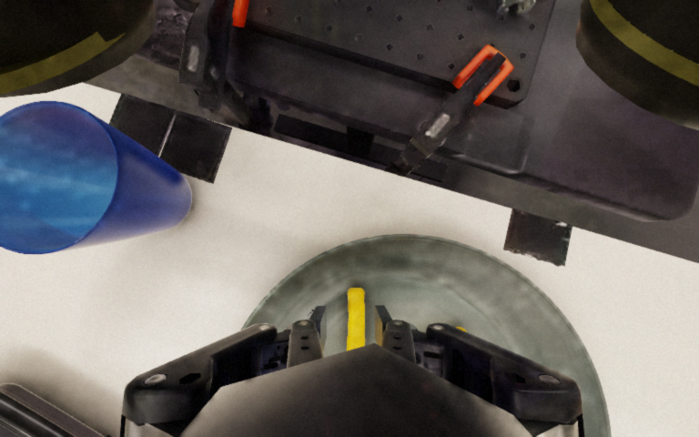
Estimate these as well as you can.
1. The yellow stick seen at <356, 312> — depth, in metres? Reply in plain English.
The estimated depth of the yellow stick seen at <356, 312> from the camera is 0.176 m.
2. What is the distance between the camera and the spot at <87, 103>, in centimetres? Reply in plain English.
In this image, the depth of the spot at <87, 103> is roughly 21.0 cm.
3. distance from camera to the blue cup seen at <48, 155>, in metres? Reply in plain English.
The depth of the blue cup seen at <48, 155> is 0.150 m.
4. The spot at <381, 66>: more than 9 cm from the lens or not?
yep
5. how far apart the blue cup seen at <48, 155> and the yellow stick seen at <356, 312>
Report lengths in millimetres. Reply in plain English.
The 3D distance between the blue cup seen at <48, 155> and the yellow stick seen at <356, 312> comes to 216 mm.
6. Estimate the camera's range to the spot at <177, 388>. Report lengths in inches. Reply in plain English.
The distance between the lens and the spot at <177, 388> is 2.8 in.
